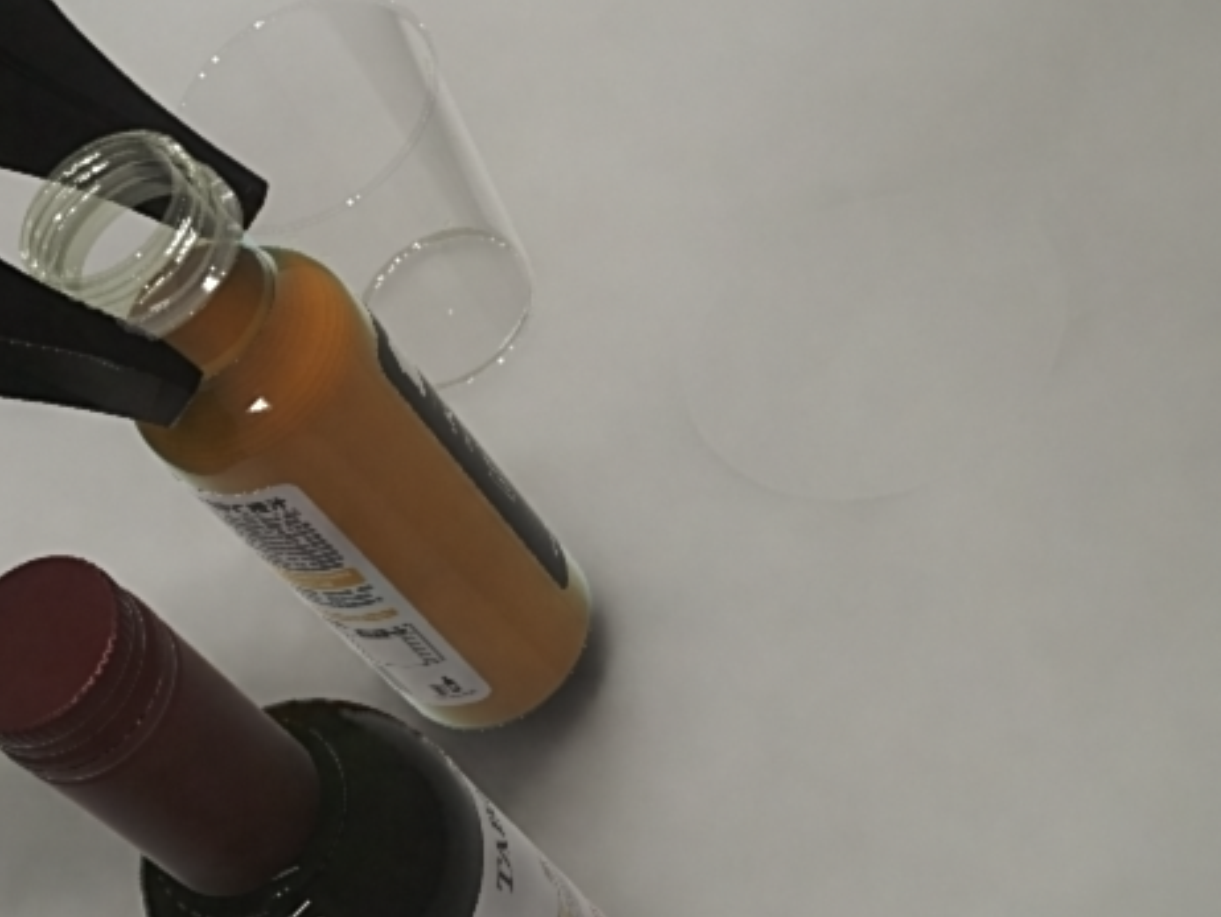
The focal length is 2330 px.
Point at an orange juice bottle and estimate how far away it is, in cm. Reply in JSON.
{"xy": [281, 358], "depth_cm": 45.8}
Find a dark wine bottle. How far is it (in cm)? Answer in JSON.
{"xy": [244, 831], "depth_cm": 36.8}
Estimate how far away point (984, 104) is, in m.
0.623
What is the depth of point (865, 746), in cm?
54.1
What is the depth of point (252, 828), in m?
0.369
